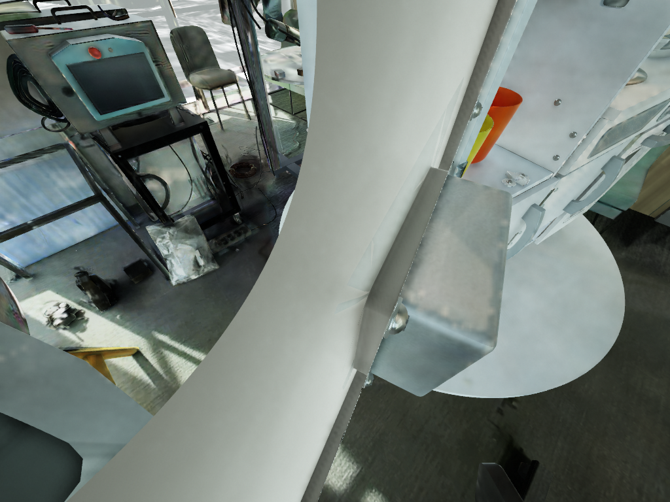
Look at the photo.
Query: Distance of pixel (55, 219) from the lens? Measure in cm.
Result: About 99.6 centimetres.
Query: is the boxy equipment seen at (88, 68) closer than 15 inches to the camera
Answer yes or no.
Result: No
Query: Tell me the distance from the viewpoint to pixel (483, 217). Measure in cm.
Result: I'd estimate 10.5 centimetres.
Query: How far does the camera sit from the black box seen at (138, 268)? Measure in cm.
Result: About 154.4 centimetres.
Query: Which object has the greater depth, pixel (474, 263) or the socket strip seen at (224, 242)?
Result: The socket strip seen at (224, 242), by depth.
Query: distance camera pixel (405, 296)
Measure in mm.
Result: Somewhere near 81 millimetres.
